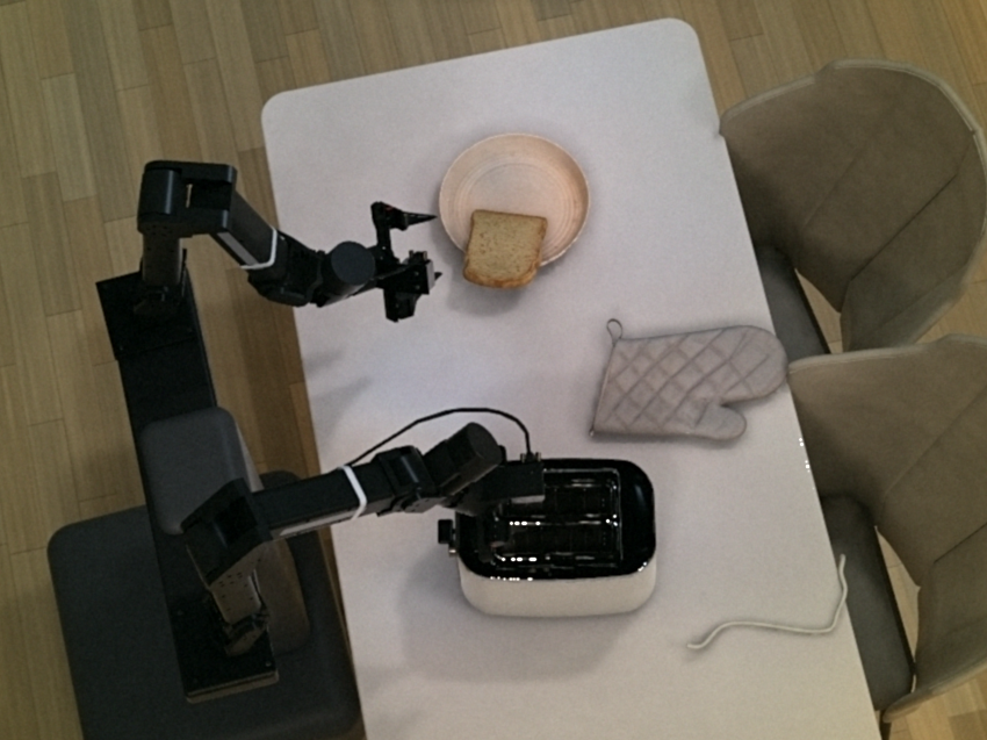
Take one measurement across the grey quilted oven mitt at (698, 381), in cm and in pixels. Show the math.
Physical size ≈ 25.7 cm
Opposite edges: (603, 377), (780, 386)
Size in pixels = √((780 − 603)² + (386 − 377)²) = 177 px
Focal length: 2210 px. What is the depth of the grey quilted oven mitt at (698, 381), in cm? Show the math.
Distance = focal length × physical size ÷ size in pixels = 2210 × 25.7 ÷ 177 = 320.9 cm
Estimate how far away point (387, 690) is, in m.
3.117
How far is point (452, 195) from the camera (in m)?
3.381
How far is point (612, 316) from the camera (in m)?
3.306
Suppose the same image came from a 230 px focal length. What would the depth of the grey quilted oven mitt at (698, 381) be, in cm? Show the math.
Distance = focal length × physical size ÷ size in pixels = 230 × 25.7 ÷ 177 = 33.4 cm
